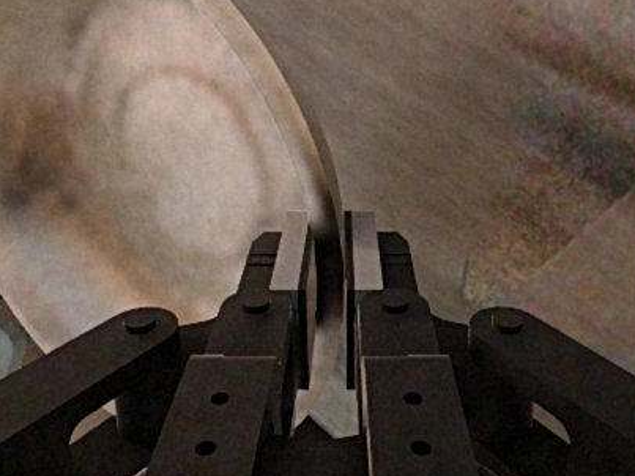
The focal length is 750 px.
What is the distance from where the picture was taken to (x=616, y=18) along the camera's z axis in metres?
0.21

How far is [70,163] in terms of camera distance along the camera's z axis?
0.800ft

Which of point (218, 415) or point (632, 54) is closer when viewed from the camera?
point (218, 415)

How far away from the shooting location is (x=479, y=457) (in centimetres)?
12.6

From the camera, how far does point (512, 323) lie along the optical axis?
11.8cm

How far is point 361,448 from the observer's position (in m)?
0.10

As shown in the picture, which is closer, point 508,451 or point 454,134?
point 508,451

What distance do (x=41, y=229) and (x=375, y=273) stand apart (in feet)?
0.48

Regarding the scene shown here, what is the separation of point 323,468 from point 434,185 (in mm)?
183

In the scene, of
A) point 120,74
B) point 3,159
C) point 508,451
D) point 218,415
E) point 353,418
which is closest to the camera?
point 218,415

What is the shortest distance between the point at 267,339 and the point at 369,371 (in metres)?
0.02

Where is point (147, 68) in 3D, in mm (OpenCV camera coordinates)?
(-47, -47, 207)

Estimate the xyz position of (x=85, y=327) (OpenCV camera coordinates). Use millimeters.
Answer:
(-74, 28, 243)

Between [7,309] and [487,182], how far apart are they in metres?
1.70

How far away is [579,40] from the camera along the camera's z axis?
22.3 cm

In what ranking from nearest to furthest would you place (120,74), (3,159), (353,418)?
(120,74)
(3,159)
(353,418)

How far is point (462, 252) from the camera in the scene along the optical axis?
270mm

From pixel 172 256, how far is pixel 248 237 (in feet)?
0.12

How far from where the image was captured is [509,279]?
0.863 ft

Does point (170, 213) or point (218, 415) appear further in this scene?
point (170, 213)

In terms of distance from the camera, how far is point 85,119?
0.23 meters

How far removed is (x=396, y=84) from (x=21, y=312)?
0.476 feet

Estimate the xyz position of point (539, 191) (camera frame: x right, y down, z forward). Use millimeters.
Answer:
(74, -16, 246)
